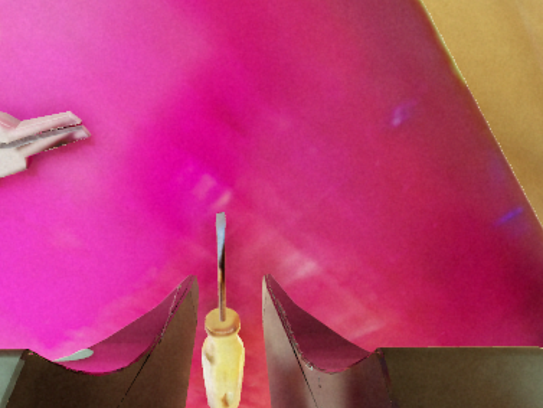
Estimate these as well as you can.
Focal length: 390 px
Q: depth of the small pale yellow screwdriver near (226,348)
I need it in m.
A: About 0.169 m from the camera.
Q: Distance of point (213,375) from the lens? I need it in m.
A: Looks like 0.175 m.
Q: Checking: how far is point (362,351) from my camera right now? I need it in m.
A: Maybe 0.078 m.
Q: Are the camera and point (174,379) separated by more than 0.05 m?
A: Yes
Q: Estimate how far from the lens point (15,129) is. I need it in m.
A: About 0.112 m.
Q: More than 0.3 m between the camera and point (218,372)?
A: No
